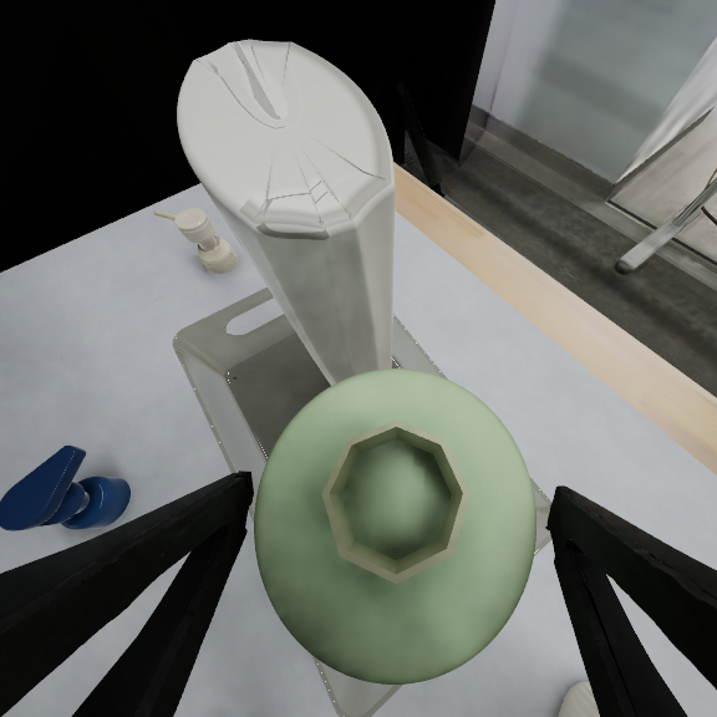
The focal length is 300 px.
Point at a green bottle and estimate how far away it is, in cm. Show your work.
Location: (352, 481)
Edges: (253, 526), (536, 526)
Apparent size = 536 − 253 = 283 px
Physical size ≈ 7.4 cm
Distance from the camera = focal length × physical size ÷ apparent size = 300 × 7.4 ÷ 283 = 7.8 cm
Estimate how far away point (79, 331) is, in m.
0.310
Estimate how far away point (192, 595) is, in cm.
7.1
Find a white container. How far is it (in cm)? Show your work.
Location: (331, 264)
Edges: (241, 246), (391, 151)
Apparent size = √((391 − 241)² + (246 − 151)²) = 178 px
Physical size ≈ 5.0 cm
Distance from the camera = focal length × physical size ÷ apparent size = 300 × 5.0 ÷ 178 = 8.4 cm
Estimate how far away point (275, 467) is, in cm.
8.5
